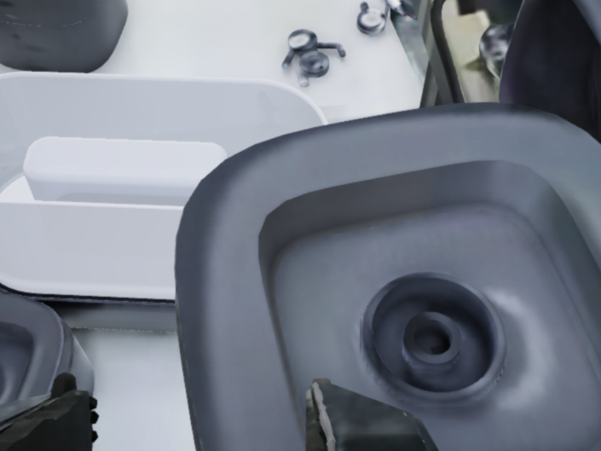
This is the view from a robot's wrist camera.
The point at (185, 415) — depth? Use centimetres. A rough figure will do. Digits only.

37

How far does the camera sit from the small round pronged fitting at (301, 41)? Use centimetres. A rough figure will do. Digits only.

48

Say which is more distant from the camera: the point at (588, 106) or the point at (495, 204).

point at (588, 106)

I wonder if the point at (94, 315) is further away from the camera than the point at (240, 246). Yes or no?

yes

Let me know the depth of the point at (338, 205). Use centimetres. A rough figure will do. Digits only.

13

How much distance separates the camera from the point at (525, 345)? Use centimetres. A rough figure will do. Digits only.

13

